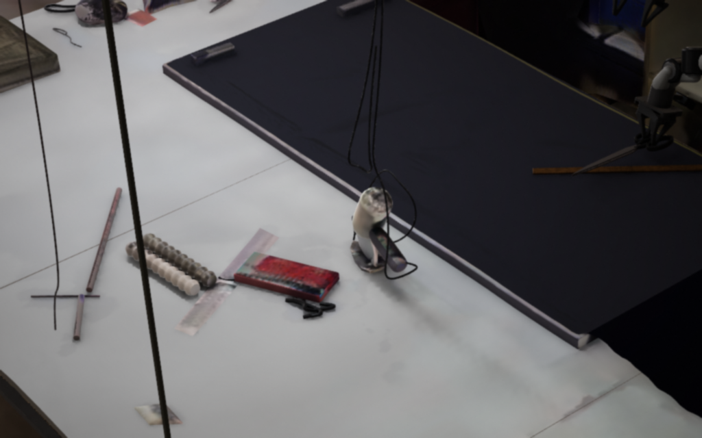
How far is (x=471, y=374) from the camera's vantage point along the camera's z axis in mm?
3544

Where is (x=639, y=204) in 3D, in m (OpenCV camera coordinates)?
(0.666, -0.032, 3.977)

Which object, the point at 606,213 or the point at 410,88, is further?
the point at 410,88

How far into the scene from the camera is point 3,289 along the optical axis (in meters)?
3.878

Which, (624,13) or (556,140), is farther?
(624,13)

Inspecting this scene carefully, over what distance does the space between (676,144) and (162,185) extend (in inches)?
49.58

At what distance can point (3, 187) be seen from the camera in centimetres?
423.5

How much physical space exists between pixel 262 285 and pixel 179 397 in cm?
39.7

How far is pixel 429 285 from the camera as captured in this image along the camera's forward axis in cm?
380.7

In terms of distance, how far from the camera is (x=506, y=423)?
3409mm

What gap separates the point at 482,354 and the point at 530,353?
3.93 inches

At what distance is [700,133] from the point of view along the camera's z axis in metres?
5.606

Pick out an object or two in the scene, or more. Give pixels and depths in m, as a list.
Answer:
- long thin rod (105, 232): 4.021 m
- red rectangular case (263, 268): 3.854 m
- translucent flat strip (203, 306): 3.781 m
- long wooden ruler (679, 169): 4.085 m

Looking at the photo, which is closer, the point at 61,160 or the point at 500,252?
the point at 500,252

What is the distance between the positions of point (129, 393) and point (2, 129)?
46.75 inches

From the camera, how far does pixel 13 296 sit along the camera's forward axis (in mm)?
3852

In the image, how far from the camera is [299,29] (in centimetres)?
478.9

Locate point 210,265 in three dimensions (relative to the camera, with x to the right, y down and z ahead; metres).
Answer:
(-0.319, 0.105, 3.915)
